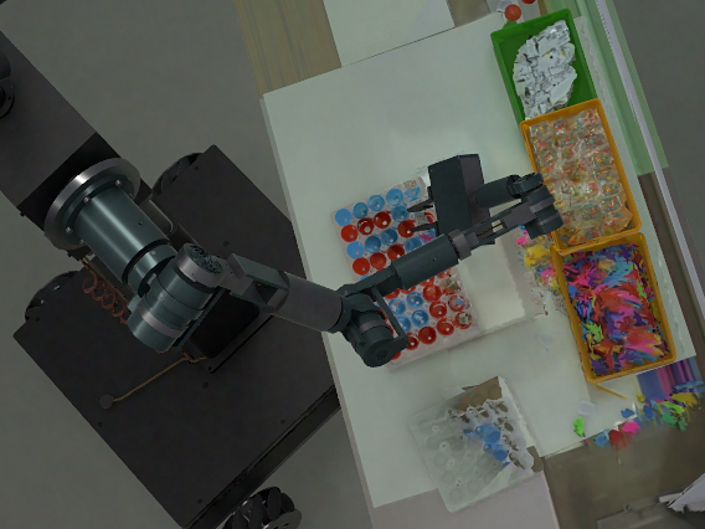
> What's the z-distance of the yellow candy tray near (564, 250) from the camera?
Roughly 3.59m.
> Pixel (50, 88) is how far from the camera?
Roughly 3.20m.
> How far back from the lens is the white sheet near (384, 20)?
Roughly 3.87m.
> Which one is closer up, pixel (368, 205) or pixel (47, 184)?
Pixel (47, 184).
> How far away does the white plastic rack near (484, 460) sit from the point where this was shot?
Roughly 3.58m.
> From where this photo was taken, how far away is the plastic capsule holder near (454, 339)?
Roughly 3.64m.
